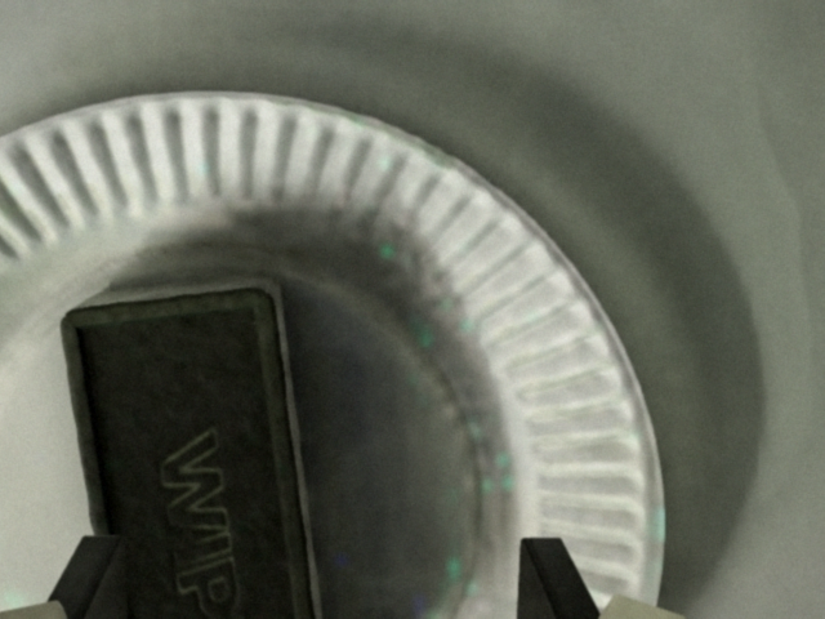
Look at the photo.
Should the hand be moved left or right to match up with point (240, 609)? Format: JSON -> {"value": "left"}
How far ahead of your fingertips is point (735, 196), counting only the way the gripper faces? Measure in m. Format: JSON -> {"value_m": 0.088}
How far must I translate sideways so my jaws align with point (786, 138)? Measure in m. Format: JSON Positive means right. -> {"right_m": 0.117}
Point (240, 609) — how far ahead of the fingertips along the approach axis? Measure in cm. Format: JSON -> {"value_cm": 4.9}
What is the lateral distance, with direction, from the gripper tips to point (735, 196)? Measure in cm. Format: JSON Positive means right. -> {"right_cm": 10.5}
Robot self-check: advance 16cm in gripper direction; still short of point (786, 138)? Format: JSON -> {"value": false}
